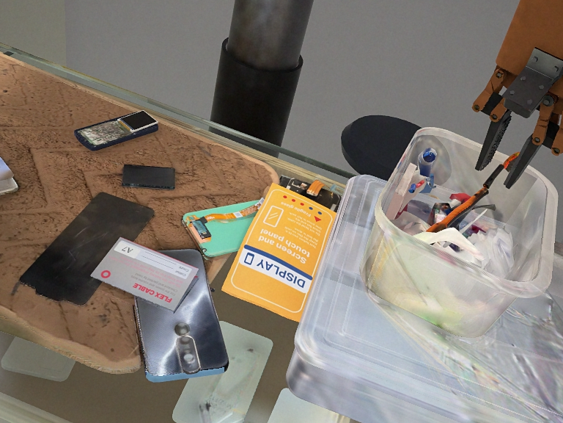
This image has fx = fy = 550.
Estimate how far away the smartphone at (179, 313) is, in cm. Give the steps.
Actual size ≈ 7.9 cm
Opposite edges: (137, 319), (215, 308)
Size in the image = √((215 - 137)² + (319 - 308)²) = 79 px
Distance from the camera = focal length × actual size / size in the image = 550 × 7.9 / 79 = 55.0 cm
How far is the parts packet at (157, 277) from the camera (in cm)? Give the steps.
Actual size ≈ 9.5 cm
Opposite edges: (105, 256), (186, 290)
Size in the image = √((186 - 105)² + (290 - 256)²) = 88 px
Distance from the camera = focal length × actual size / size in the image = 550 × 9.5 / 88 = 59.4 cm
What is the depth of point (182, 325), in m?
0.549
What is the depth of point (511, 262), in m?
0.569
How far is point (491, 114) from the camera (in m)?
0.518
